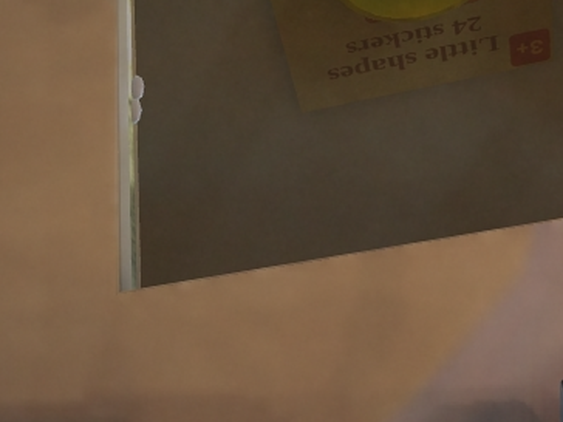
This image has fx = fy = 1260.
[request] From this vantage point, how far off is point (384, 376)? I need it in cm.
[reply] roughly 19.4 centimeters
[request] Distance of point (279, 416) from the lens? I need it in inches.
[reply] roughly 7.6 inches
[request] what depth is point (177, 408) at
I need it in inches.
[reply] roughly 7.7 inches
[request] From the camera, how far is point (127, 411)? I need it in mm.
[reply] roughly 198 millimeters
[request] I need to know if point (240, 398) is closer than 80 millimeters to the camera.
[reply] no
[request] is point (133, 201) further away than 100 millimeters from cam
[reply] yes
